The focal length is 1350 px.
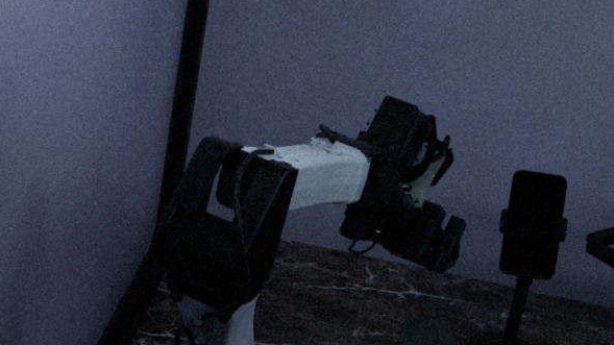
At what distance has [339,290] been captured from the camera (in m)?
1.961

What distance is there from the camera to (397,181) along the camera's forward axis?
141.1cm

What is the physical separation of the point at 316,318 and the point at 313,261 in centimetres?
16.8

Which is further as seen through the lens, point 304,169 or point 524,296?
point 524,296

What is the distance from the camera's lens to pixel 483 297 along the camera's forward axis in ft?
6.613

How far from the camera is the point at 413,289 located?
78.82 inches

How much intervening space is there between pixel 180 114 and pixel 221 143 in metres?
0.849

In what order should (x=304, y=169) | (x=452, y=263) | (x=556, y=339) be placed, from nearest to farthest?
(x=304, y=169) → (x=452, y=263) → (x=556, y=339)

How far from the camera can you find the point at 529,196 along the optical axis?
177.0cm

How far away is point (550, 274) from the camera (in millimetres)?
1722

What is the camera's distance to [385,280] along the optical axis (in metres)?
2.011

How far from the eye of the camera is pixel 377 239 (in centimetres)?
152.8

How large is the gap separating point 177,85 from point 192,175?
0.836 metres

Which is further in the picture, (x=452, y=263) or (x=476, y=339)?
(x=476, y=339)

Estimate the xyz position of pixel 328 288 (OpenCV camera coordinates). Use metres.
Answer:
(0.032, 0.167, 1.961)

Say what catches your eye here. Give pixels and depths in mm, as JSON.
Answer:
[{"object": "small phone stand", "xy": [425, 341], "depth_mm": 1749}]

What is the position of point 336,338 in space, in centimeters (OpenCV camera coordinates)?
(4.0, 22.4, 183.7)

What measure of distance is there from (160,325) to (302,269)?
11.31 inches
